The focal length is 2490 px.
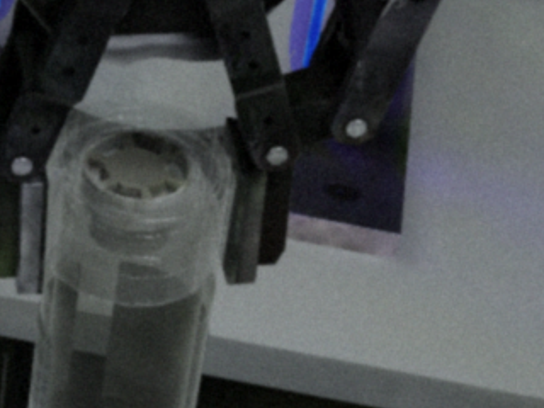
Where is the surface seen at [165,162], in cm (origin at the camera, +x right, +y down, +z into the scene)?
(-2.6, -1.0, 60.0)

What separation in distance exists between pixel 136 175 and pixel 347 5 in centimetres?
6.4

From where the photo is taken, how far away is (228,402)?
58.47 inches

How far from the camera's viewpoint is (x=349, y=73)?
579mm

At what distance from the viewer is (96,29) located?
547 mm

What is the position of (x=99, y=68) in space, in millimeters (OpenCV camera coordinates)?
(-78, -61, 1121)

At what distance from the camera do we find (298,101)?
0.59 meters

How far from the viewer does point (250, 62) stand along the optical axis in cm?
56.5

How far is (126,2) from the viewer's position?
1.777 feet

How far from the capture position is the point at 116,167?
1.953ft

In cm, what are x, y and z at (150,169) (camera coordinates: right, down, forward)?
(-2.9, -0.8, 59.6)

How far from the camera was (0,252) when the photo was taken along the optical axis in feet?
1.96

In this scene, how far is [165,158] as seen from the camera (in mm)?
601
